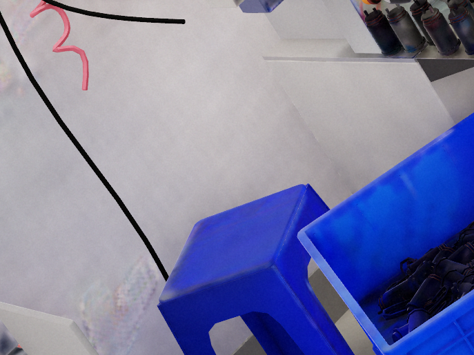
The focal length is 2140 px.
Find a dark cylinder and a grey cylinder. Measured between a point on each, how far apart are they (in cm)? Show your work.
Dark cylinder: pixel (442, 27), depth ≈ 391.9 cm
Grey cylinder: pixel (401, 29), depth ≈ 401.6 cm
Difference across the image ≈ 6.7 cm
Depth difference = 401.6 − 391.9 = 9.7 cm
Straight-line distance = √(difference across the image² + depth difference²) = √(6.7² + 9.7²) = 11.8 cm
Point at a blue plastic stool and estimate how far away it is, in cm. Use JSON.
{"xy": [243, 249], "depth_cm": 428.8}
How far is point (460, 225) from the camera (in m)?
4.04
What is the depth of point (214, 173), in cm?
469.3
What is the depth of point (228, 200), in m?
4.72
